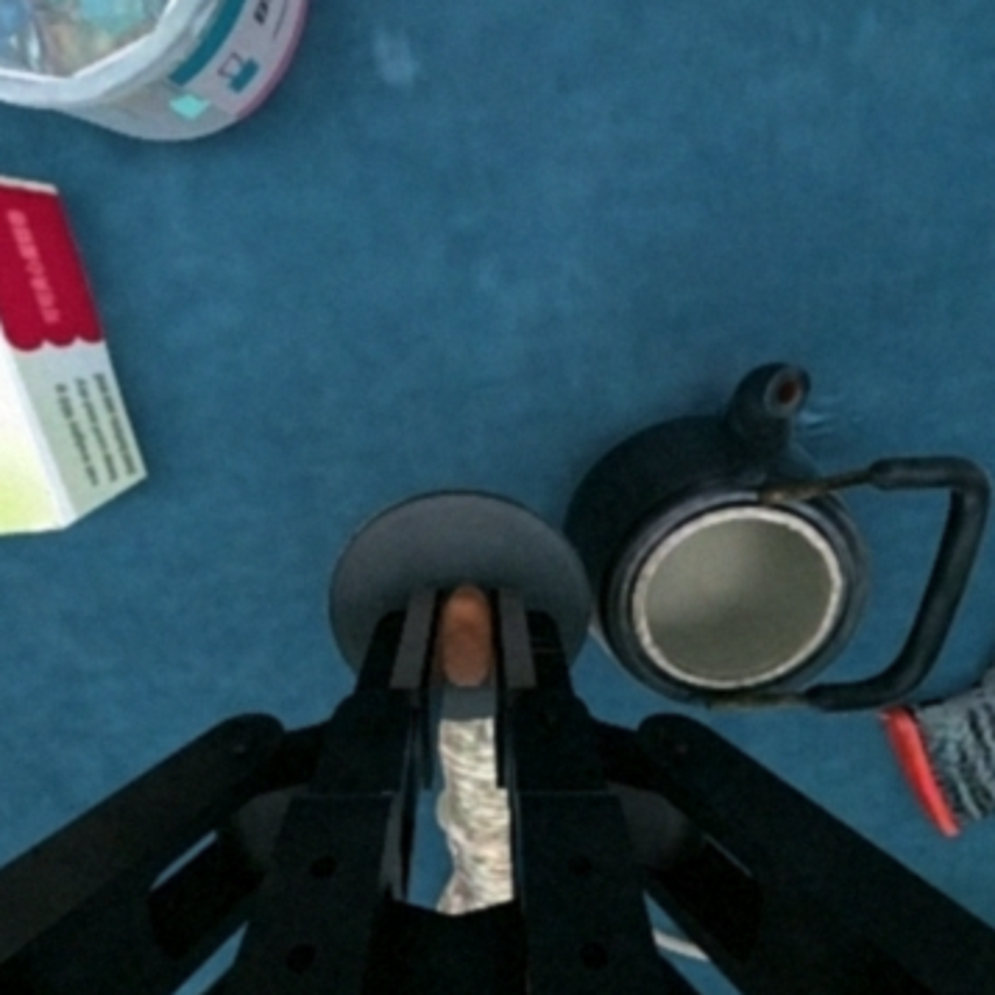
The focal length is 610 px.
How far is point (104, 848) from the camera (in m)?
0.07
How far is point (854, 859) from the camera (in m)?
0.07
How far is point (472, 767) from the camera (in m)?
0.22
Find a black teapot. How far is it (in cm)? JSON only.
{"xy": [737, 522], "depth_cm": 22.4}
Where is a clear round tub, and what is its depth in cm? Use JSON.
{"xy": [202, 96], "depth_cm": 16.3}
